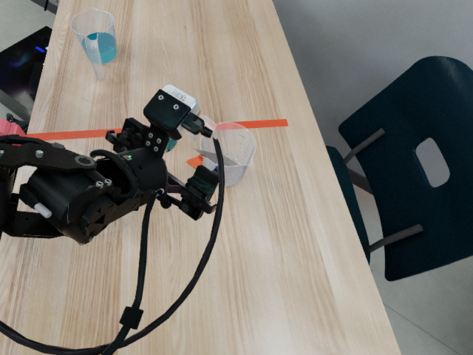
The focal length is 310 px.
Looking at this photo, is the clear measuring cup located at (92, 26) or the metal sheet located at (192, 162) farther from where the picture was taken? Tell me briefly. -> The clear measuring cup is the more distant one.
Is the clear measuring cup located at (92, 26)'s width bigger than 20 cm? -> No
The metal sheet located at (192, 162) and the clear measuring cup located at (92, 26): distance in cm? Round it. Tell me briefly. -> I'd say 52 cm.
